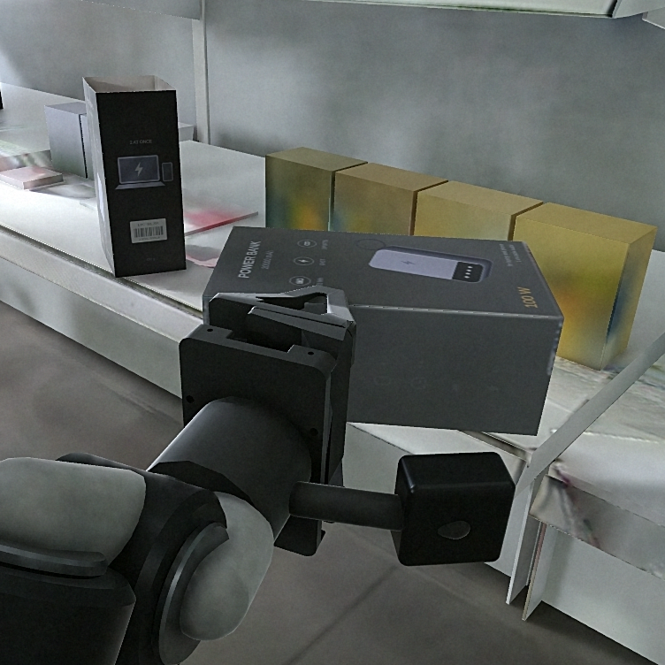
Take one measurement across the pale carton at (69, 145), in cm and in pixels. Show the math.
Actual span ≈ 10.5 cm
Edge pixels: (64, 103), (73, 174)
Span in pixels = √((73 - 64)² + (174 - 103)²) = 72 px
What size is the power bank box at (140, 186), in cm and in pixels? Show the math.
Actual span ≈ 20.6 cm
Edge pixels: (128, 76), (150, 274)
Span in pixels = √((150 - 128)² + (274 - 76)²) = 199 px
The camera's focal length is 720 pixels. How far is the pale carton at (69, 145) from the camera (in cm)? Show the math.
Depth = focal length · actual span / span in pixels = 720 · 10.5 / 72 = 105.0 cm
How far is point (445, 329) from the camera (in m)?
0.361
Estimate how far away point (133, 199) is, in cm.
69.7
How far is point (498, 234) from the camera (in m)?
0.601
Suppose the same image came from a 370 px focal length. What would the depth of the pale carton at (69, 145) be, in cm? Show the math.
Depth = focal length · actual span / span in pixels = 370 · 10.5 / 72 = 54.0 cm
